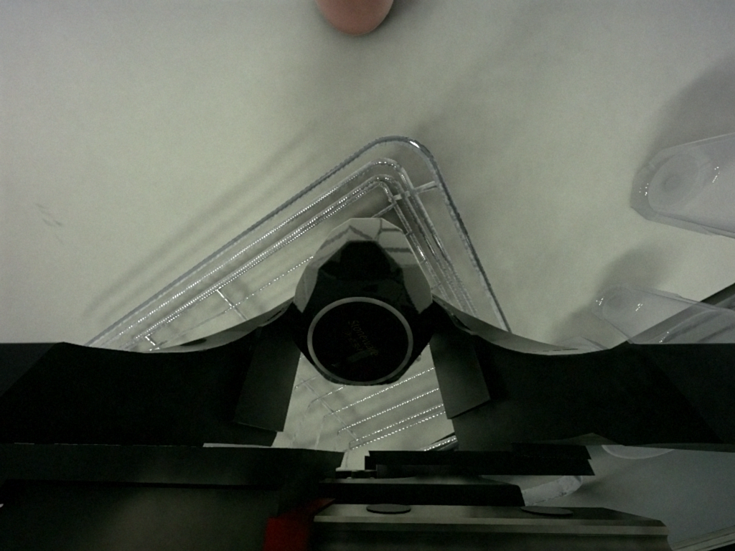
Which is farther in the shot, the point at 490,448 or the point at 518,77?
the point at 518,77

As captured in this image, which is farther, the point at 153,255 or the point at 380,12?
the point at 153,255

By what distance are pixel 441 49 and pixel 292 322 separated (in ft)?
0.751

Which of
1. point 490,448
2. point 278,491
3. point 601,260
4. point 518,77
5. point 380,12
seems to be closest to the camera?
point 278,491

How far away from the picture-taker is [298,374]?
26.6 centimetres

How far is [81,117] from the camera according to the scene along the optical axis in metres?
0.197

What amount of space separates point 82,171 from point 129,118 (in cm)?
7.4

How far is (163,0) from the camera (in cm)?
16.9

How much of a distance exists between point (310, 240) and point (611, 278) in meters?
0.323

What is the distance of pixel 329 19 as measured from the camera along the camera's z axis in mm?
163

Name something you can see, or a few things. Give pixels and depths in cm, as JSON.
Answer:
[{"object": "clear dish rack", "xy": [245, 267], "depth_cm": 18.6}, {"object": "black mug", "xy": [359, 303], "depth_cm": 9.4}]

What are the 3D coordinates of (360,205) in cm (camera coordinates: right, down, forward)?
(-0.7, -6.8, 22.0)

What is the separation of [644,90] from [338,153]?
25.4 cm

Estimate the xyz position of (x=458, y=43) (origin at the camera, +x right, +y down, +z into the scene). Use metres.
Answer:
(0.070, -0.179, 0.176)

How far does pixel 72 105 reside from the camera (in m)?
0.194

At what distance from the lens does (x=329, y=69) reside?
0.183 m

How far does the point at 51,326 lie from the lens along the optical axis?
0.278 meters

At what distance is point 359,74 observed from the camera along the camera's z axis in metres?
0.183
